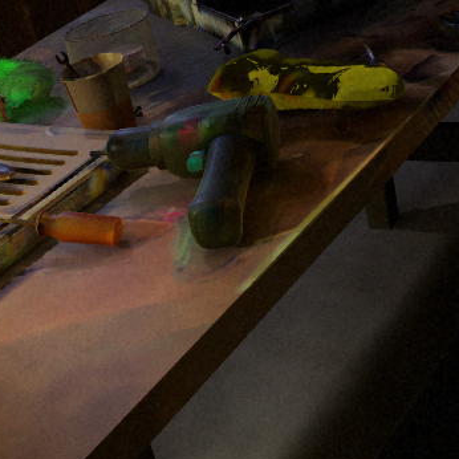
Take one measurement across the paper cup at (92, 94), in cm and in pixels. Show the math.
Actual size ≈ 6.4 cm
Edges: (70, 98), (128, 88)
Size in pixels = √((128 − 70)² + (98 − 88)²) = 59 px
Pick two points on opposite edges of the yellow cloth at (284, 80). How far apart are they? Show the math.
Actual size ≈ 18.2 cm
Edges: (216, 71), (400, 97)
Size in pixels = √((400 − 216)² + (97 − 71)²) = 186 px
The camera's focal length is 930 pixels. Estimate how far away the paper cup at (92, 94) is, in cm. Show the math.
Depth = focal length × actual size ÷ size in pixels = 930 × 6.4 ÷ 59 = 100.9 cm
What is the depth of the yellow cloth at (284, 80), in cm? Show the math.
Depth = focal length × actual size ÷ size in pixels = 930 × 18.2 ÷ 186 = 91.0 cm
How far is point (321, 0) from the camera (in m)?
1.155
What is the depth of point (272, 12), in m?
1.147
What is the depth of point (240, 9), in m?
1.307
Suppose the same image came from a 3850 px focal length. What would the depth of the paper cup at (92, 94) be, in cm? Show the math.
Depth = focal length × actual size ÷ size in pixels = 3850 × 6.4 ÷ 59 = 417.6 cm
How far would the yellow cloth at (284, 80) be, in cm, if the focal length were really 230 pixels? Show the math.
Depth = focal length × actual size ÷ size in pixels = 230 × 18.2 ÷ 186 = 22.5 cm
